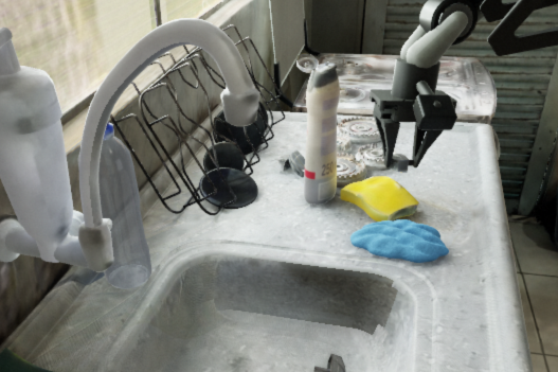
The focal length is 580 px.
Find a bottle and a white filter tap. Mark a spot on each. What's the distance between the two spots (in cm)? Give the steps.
Bottle: pixel (318, 149), depth: about 84.8 cm
White filter tap: pixel (30, 99), depth: about 47.4 cm
Gap across the image: about 29.4 cm
Depth gap = 84.8 - 47.4 = 37.4 cm
Distance = sqrt(gap across the image^2 + depth gap^2) = sqrt(29.4^2 + 37.4^2) = 47.6 cm
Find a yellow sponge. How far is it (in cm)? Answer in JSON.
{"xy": [389, 197], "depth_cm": 85.6}
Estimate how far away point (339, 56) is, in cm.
185.2
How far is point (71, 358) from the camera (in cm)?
64.2
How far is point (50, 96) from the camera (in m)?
0.491
